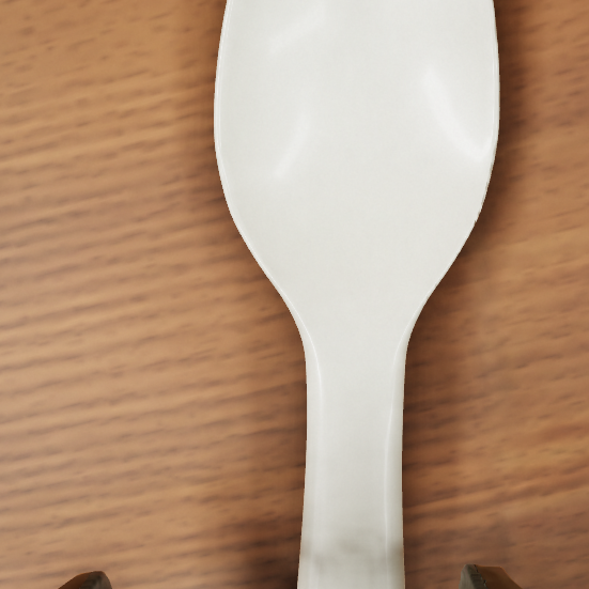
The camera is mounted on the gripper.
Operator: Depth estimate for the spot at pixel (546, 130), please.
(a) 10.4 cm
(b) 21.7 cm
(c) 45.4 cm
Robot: a
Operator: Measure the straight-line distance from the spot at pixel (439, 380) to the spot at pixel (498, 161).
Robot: 2.9 cm
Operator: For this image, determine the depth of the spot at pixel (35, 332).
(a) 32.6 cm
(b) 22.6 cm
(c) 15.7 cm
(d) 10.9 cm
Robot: d
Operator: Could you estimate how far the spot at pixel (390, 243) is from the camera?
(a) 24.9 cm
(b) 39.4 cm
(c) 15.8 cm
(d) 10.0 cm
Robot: d
